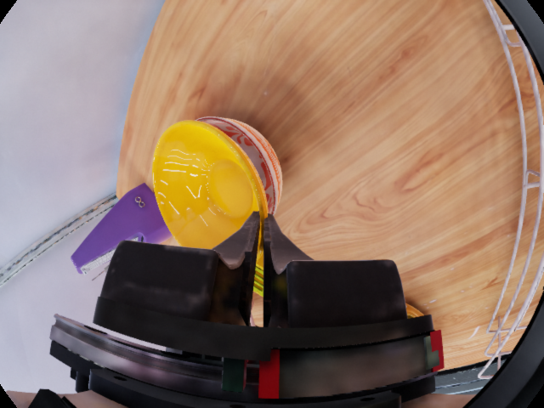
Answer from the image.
From where the picture was taken, the white wire dish rack @ (524, 172) is about 8.4cm away.
Of the surface at (93, 111) and the surface at (201, 195), the camera is farther from the surface at (93, 111).
The surface at (205, 113) lies at roughly 23.6cm from the camera.
A string stretched from the surface at (245, 21) to the white wire dish rack @ (524, 172) would measure 26.2cm.
The depth of the surface at (296, 331) is 2.7cm.
